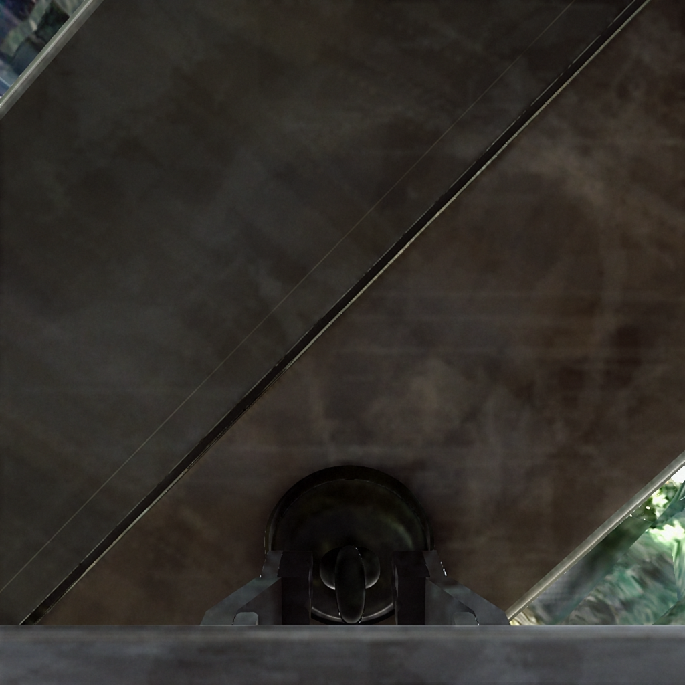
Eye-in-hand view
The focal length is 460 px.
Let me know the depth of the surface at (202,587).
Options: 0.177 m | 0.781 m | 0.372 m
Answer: 0.177 m
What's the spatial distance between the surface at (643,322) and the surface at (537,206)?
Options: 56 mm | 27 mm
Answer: 56 mm
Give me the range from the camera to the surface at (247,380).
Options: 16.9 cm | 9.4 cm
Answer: 16.9 cm
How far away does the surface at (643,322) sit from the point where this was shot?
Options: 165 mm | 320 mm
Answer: 165 mm
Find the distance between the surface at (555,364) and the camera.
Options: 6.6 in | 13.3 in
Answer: 6.6 in
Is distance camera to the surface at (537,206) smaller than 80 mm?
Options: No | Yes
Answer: No
